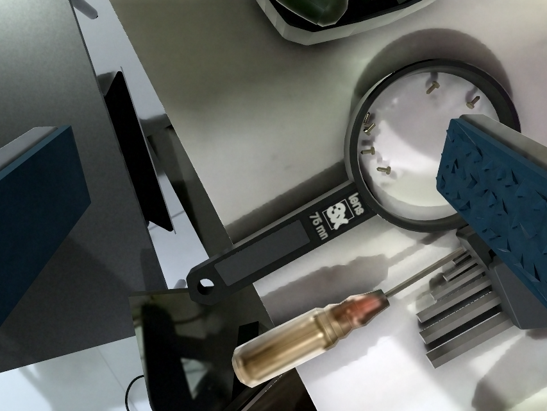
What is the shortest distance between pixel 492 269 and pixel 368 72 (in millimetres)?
119

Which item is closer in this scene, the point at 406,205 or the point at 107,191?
the point at 406,205

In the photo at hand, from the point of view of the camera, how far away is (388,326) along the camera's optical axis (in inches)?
8.88

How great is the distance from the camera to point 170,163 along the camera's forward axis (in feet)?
2.295

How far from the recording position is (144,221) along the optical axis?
2.026 ft

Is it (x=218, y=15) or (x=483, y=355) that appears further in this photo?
(x=483, y=355)

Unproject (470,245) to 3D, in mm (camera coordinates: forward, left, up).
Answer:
(208, -102, -21)

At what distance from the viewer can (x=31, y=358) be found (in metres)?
0.640

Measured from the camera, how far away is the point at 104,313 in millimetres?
633

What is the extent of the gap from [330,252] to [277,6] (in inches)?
4.90

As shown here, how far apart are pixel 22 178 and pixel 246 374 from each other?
0.540 feet

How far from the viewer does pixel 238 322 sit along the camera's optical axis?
58.1 centimetres

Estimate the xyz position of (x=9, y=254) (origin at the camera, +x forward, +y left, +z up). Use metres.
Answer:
(0.065, 0.044, -0.008)

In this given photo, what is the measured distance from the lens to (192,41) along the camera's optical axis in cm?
19.8

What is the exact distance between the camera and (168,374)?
1.935 feet

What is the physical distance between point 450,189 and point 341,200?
108 mm

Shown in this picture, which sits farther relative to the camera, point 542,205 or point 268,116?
point 268,116
